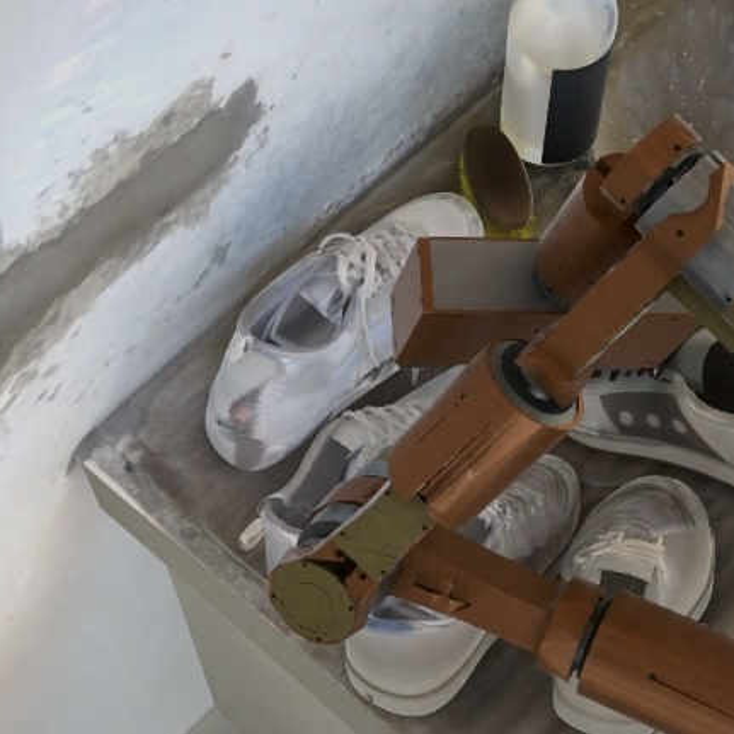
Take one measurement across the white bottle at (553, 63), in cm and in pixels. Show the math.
True span: about 9.2 cm
Edges: (505, 58), (609, 69)
Span in pixels = sqrt((609 - 505)^2 + (69 - 58)^2) = 105 px
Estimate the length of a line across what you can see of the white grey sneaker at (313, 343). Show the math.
True span: about 32.0 cm
Edges: (209, 435), (471, 206)
Span in pixels = sqrt((471 - 209)^2 + (435 - 206)^2) = 348 px
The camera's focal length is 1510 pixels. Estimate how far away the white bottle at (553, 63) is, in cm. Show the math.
Distance from the camera = focal length * true span / span in pixels = 1510 * 9.2 / 105 = 132.3 cm
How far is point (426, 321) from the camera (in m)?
0.799
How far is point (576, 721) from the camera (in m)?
1.154
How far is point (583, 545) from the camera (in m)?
1.225
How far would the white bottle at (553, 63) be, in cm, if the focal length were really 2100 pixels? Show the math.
Distance from the camera = focal length * true span / span in pixels = 2100 * 9.2 / 105 = 184.0 cm
